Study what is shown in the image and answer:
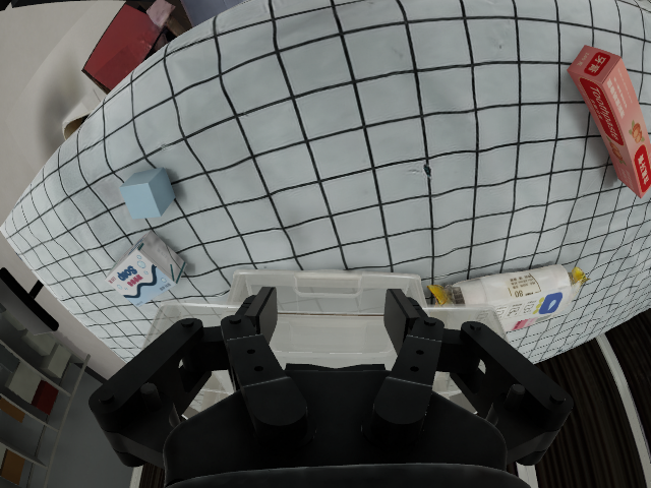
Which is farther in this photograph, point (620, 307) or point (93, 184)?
point (620, 307)

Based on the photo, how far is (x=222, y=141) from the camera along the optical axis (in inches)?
8.77

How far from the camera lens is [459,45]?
169 millimetres

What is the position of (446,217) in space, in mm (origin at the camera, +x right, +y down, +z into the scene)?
(119, -27, 273)

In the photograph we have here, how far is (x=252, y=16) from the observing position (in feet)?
0.590

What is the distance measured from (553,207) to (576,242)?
0.302ft

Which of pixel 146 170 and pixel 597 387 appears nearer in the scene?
pixel 146 170

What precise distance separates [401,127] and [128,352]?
0.618 meters

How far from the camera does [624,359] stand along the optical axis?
1.926ft

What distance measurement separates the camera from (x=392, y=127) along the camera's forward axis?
0.722ft

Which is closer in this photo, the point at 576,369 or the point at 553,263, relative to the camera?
the point at 553,263

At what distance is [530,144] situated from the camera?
220mm

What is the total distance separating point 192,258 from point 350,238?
17.8 cm

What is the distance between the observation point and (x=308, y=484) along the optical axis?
2.3 cm

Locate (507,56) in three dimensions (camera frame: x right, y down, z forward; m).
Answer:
(0.146, -0.151, 0.171)

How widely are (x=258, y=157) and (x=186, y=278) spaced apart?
18.8cm

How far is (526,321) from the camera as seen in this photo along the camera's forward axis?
1.063 feet
